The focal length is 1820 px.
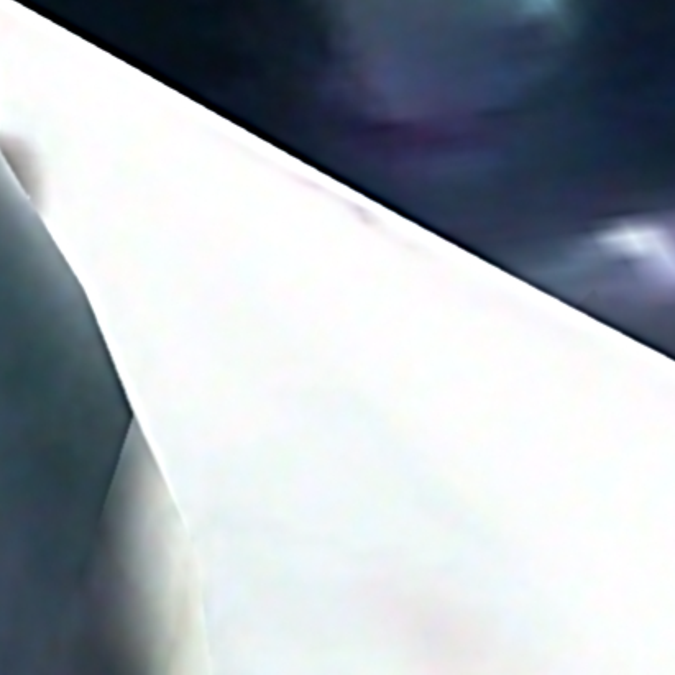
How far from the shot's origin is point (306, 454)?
0.693 ft

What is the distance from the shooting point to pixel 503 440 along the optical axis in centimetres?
22.2

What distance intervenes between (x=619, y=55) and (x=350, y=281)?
108.1 cm

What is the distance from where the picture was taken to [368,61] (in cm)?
128.9

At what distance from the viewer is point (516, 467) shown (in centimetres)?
22.0

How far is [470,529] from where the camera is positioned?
0.210 meters

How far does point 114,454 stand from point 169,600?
13 mm

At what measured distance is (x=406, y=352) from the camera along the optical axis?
0.230 metres

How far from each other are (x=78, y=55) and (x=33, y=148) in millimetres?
30

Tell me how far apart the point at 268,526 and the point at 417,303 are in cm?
4.8

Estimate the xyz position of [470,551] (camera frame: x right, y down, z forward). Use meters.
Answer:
(0.015, 0.024, 0.208)

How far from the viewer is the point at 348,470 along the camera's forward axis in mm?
212

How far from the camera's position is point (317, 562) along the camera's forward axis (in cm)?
20.0

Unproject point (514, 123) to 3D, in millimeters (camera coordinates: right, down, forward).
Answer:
(116, -139, 1214)

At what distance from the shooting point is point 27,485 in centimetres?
11.7

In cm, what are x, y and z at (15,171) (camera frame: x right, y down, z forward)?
(-4.0, -2.1, 23.0)
